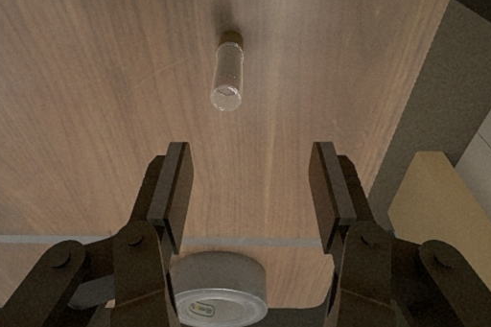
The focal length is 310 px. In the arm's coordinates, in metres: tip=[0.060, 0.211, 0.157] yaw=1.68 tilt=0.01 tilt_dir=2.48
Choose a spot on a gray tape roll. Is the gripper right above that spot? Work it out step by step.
Gray tape roll: at (221, 278)
Going straight down, the gripper lands at: (249, 36)
Gap right in the image: about -0.036 m
Gap up in the image: about -0.295 m
Image right, in the arm's axes = (cos(yaw), sin(yaw)) = (cos(1.68), sin(1.68)) = (-0.109, 0.994)
Image up, in the arm's axes = (-sin(yaw), cos(yaw)) = (-0.994, -0.109)
Move = gap right * image right + gap up * image up = -0.036 * (-0.109, 0.994) + (-0.295) * (-0.994, -0.109) = (0.297, -0.004) m
Target = tip + move = (0.060, 0.211) + (0.297, -0.004) = (0.357, 0.207) m
Distance to move = sqrt(0.297^2 + (-0.004)^2) = 0.297 m
Lined up (within 0.02 m)? 0.297 >= 0.02, so no
